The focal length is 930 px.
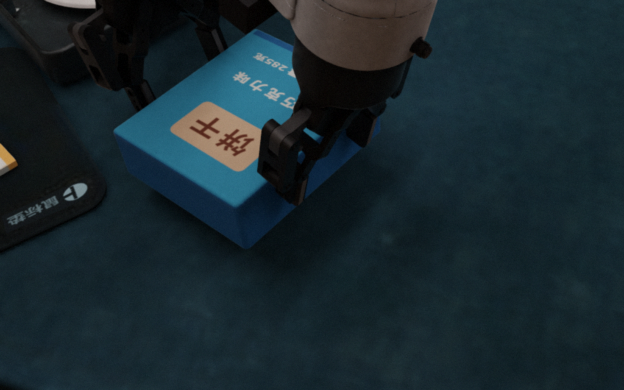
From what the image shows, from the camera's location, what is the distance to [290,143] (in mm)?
605

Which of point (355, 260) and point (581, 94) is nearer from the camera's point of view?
point (355, 260)

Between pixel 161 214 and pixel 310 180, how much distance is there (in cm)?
14.4

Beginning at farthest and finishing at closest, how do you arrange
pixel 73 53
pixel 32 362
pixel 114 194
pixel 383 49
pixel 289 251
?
pixel 73 53, pixel 114 194, pixel 289 251, pixel 32 362, pixel 383 49

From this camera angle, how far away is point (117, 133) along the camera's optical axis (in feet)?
2.45

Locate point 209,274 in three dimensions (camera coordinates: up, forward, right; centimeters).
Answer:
(-6.4, 75.1, -8.3)

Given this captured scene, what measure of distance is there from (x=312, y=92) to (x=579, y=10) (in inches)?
17.03

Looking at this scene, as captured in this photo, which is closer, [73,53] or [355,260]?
[355,260]

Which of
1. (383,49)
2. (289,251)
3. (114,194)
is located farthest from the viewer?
(114,194)

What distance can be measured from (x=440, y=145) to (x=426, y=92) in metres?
0.07

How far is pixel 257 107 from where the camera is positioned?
2.455 ft

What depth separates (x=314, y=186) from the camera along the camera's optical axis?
74.1 cm

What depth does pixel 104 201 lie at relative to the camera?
2.652ft

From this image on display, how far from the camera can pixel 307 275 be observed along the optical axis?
74.4 centimetres

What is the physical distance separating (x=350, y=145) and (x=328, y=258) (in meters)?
0.09

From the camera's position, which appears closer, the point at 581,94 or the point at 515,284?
the point at 515,284

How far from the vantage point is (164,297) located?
2.427ft

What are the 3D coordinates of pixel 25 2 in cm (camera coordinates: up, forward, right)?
(20.3, 98.4, -30.2)

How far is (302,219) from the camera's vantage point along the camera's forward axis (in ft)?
2.56

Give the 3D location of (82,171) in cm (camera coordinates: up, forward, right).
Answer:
(2.1, 82.8, -20.4)

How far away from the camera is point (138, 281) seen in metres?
0.75

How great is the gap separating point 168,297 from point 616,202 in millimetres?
375

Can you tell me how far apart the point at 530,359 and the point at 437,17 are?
0.39 m
